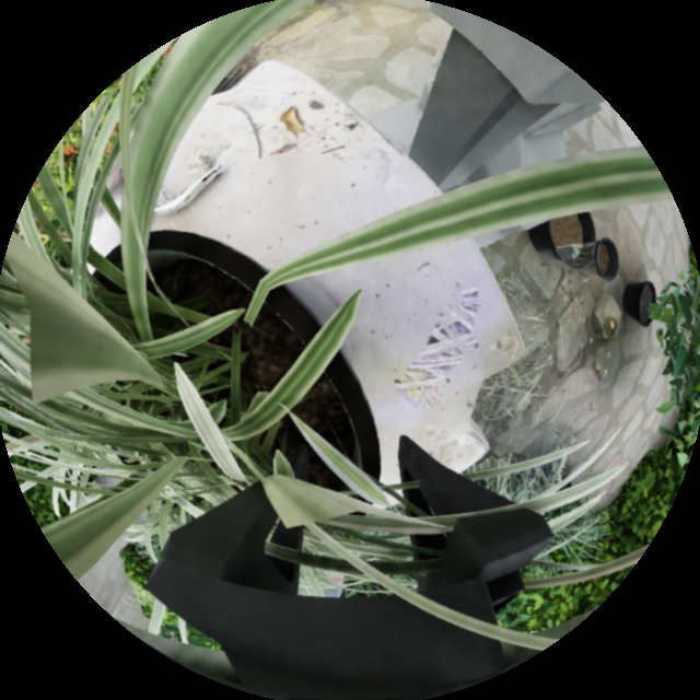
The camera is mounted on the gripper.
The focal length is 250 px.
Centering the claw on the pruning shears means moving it 16.4 centimeters to the left and 17.6 centimeters up.
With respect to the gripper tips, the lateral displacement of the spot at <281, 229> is 6.5 centimeters to the left.
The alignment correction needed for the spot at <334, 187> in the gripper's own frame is 1.5 centimeters to the left and 15.3 centimeters up.
